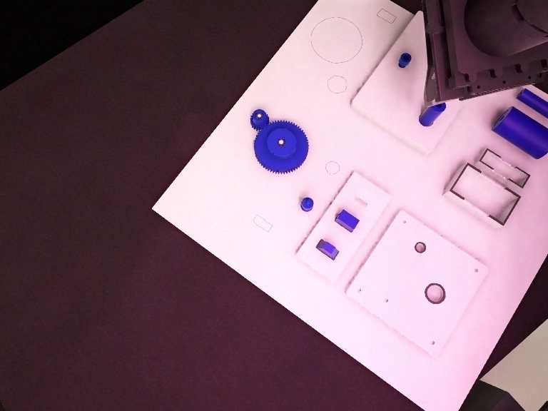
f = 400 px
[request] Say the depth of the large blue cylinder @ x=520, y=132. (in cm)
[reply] 43.3 cm
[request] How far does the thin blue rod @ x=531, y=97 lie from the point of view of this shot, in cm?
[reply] 45.8 cm
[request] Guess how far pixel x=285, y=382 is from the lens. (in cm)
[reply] 41.2 cm
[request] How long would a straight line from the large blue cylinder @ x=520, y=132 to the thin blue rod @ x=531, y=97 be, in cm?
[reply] 5.8 cm
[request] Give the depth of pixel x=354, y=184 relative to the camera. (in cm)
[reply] 44.1 cm
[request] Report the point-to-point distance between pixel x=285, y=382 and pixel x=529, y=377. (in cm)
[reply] 77.6 cm
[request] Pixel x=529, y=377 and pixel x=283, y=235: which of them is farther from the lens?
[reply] Pixel x=529, y=377
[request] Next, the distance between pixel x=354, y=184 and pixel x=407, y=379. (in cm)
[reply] 21.1 cm
